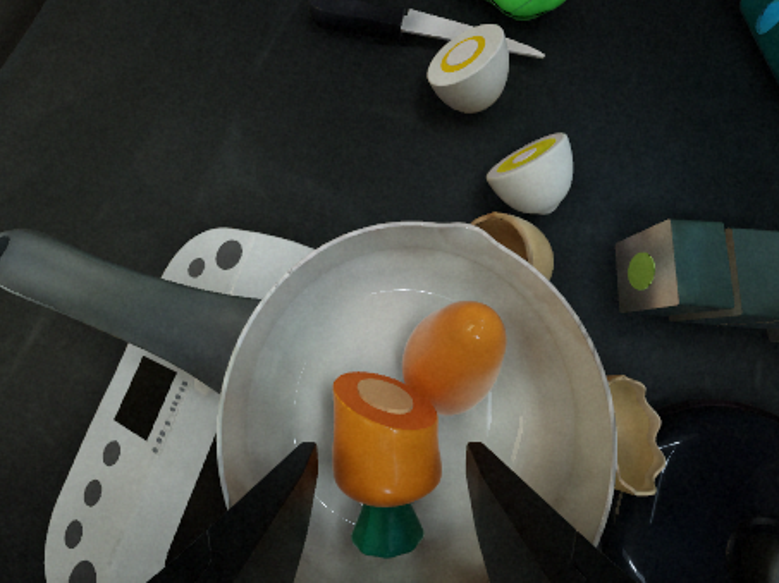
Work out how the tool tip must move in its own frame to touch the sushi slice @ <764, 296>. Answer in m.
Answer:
0.145 meters to the right, then 0.034 meters up, then 0.046 meters forward.
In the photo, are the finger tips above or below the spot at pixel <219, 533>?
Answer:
Above.
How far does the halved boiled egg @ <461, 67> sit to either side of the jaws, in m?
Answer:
0.033 meters to the right.
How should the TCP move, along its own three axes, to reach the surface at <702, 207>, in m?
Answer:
0.163 meters to the right, then 0.067 meters up, then 0.102 meters forward.
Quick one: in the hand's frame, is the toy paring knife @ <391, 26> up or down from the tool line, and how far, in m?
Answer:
0.165 meters up.
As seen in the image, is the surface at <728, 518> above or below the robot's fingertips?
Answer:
Below.
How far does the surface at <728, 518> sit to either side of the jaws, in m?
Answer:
0.132 meters to the right.
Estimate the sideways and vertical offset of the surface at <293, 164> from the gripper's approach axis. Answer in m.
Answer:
0.053 meters to the left, then 0.090 meters up.
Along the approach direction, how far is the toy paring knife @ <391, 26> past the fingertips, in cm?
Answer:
13.2 centimeters.
